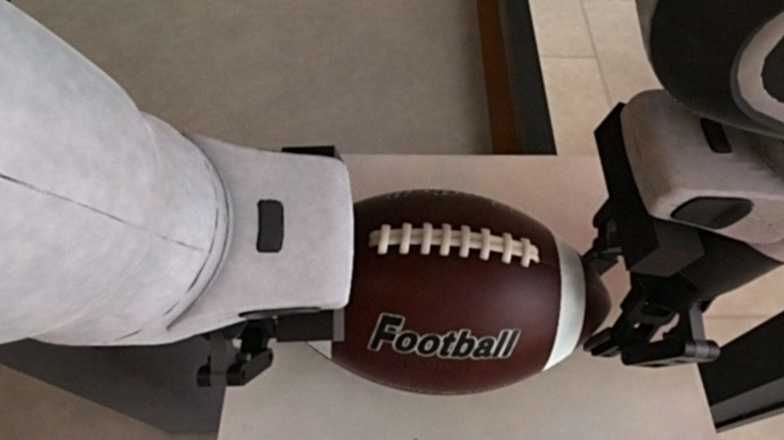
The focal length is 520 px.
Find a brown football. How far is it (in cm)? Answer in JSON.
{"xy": [450, 324], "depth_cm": 31.5}
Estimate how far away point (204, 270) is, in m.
0.189
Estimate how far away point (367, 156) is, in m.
0.560
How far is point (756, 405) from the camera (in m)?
0.573
